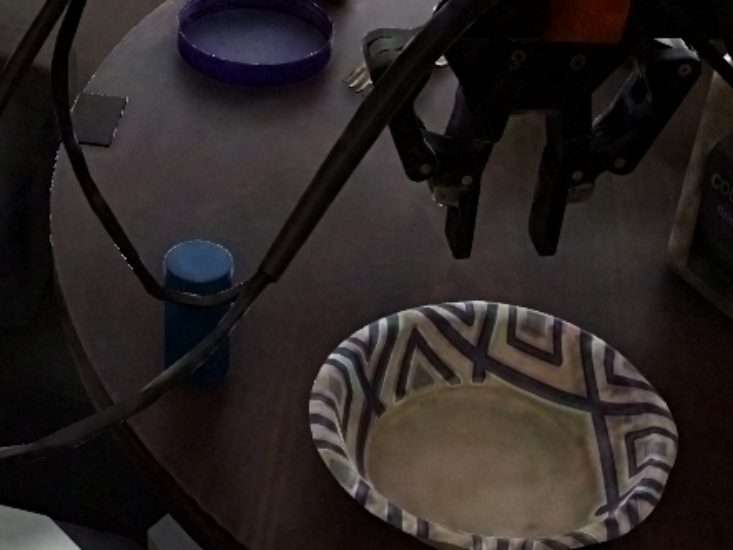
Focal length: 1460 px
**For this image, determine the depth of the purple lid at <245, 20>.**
around 90.5 centimeters

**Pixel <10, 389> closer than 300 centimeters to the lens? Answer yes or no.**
yes

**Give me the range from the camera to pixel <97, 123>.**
around 80.2 centimeters

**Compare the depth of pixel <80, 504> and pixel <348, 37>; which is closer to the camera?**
pixel <348, 37>

